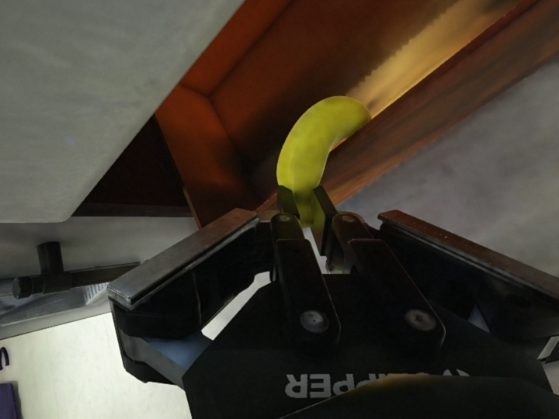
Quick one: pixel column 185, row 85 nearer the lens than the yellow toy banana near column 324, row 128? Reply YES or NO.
NO

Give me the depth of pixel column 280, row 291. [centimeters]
about 9.1 cm

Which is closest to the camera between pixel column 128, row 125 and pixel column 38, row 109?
pixel column 38, row 109

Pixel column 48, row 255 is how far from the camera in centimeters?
about 21.9 cm

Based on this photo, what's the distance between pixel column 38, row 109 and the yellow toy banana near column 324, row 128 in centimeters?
about 13.3 cm

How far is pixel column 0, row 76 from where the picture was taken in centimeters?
about 10.0 cm

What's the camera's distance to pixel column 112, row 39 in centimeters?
about 10.7 cm

